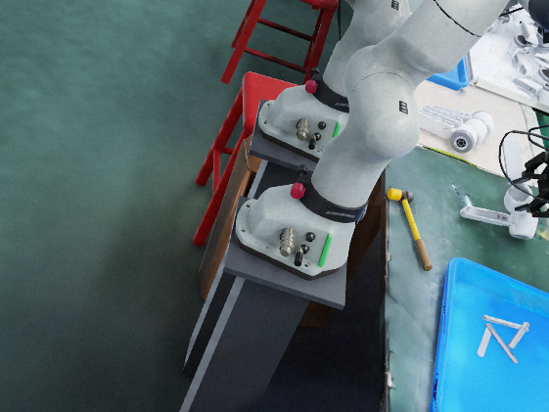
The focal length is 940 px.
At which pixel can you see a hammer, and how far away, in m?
(427, 265), 1.861 m

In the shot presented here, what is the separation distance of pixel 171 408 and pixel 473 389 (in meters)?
0.98

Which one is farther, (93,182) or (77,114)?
(77,114)

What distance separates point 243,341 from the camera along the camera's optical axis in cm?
184.0

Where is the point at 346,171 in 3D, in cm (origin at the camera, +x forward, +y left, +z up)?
(161.8, -12.5, 5.9)

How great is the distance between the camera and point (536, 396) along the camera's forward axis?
168.0 cm

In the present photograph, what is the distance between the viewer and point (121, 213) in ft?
9.54

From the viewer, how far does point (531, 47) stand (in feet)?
9.46

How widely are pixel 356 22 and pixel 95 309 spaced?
3.774 feet

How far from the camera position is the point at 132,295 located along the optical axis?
264.7 centimetres

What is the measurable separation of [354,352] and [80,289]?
2.692ft

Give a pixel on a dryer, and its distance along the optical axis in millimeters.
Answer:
[526,227], 2041 millimeters

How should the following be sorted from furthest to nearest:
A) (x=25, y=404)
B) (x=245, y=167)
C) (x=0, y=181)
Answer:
(x=0, y=181), (x=245, y=167), (x=25, y=404)

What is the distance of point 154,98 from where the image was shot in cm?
348.8

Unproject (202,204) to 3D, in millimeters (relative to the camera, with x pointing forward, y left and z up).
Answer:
(3084, 238, 6)

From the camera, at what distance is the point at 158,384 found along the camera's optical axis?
2.42m

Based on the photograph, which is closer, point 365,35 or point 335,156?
point 335,156

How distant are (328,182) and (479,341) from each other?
0.43 m

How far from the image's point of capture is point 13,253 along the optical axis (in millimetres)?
2618
